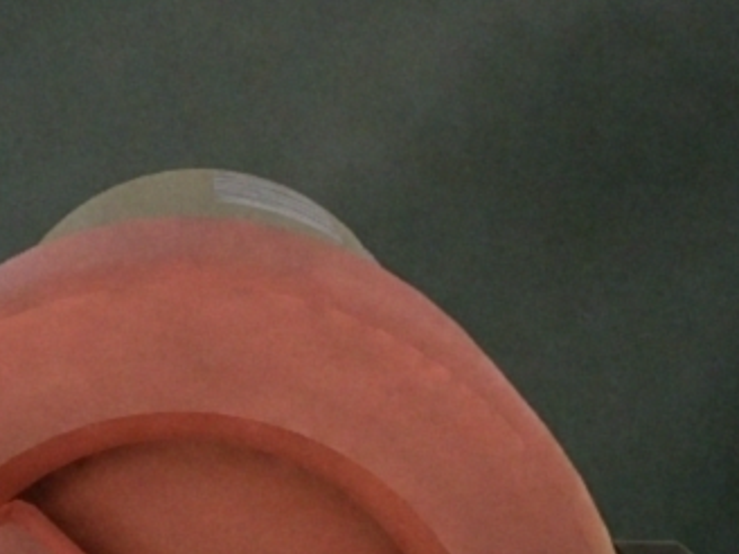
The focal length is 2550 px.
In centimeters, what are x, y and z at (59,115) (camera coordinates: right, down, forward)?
(-4.4, -2.3, 35.7)

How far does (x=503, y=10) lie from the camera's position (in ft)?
1.155

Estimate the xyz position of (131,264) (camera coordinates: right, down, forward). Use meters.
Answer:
(-0.011, -0.001, 0.118)

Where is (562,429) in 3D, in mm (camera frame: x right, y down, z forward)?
(26, 21, 347)

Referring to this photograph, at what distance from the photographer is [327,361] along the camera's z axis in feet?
0.381

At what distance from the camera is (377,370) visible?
0.117 m

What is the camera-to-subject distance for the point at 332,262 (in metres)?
0.129

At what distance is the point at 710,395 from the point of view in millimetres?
345

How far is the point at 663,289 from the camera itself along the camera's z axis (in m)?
0.347

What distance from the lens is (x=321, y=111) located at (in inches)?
13.94

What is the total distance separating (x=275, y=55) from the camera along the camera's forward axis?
35.5 centimetres

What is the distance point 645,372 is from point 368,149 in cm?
4.9

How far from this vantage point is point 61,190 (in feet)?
1.170
